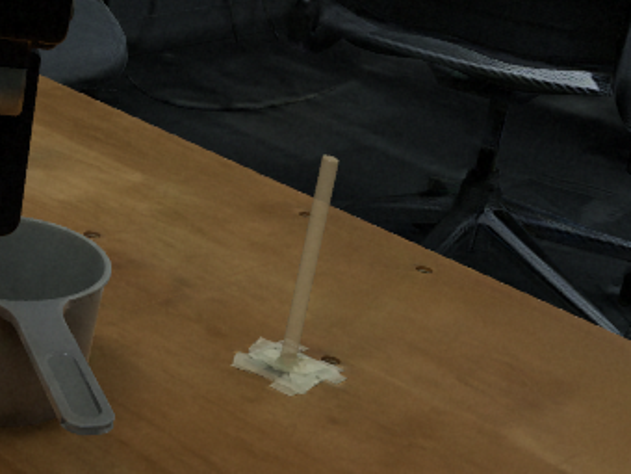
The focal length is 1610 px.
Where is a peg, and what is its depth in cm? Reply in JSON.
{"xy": [327, 184], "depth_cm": 70.1}
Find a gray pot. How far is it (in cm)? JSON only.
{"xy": [32, 348], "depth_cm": 58.6}
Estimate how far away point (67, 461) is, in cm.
62.8
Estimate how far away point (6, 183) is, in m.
0.312
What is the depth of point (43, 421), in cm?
64.9
